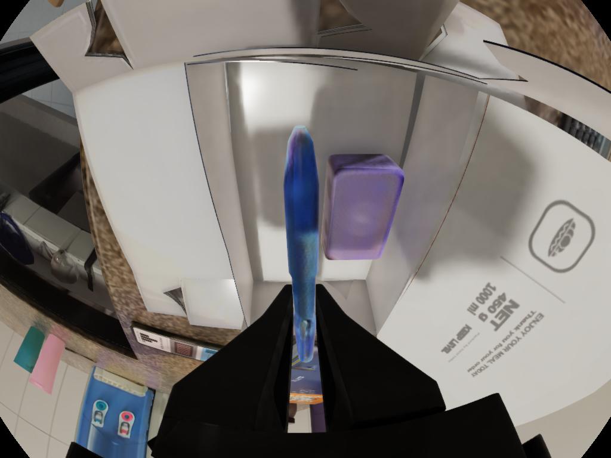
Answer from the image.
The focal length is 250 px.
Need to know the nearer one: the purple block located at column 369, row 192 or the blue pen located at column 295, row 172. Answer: The blue pen.
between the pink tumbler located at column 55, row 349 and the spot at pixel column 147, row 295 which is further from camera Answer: The pink tumbler located at column 55, row 349.
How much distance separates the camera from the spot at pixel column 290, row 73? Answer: 11.5 cm.
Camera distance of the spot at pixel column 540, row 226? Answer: 6.9 cm.
